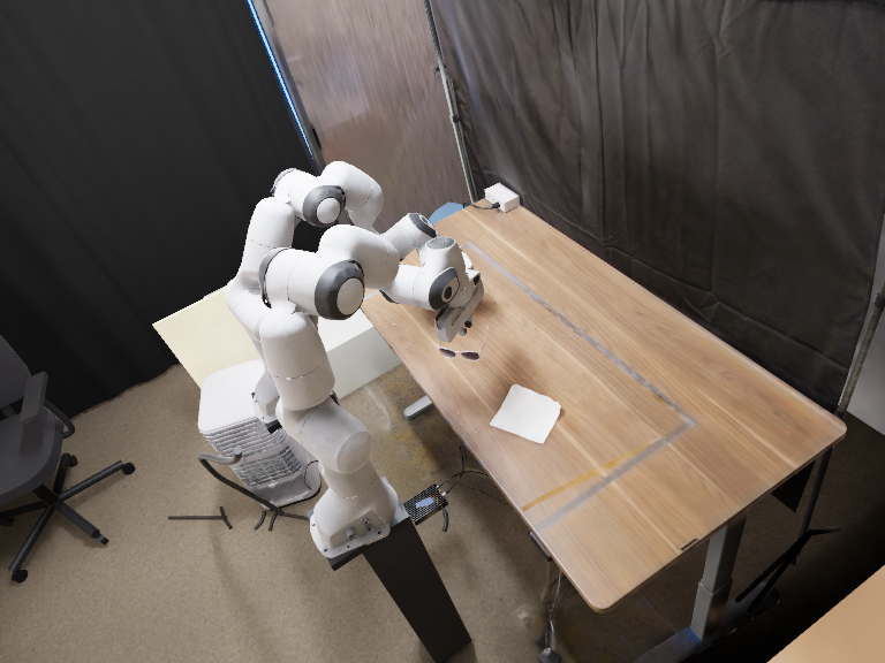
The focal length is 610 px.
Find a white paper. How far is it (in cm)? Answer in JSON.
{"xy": [517, 412], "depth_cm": 162.5}
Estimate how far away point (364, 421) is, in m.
2.87
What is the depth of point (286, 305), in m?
1.09
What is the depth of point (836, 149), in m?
1.16
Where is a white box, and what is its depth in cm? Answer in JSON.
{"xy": [511, 198], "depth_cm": 227.7}
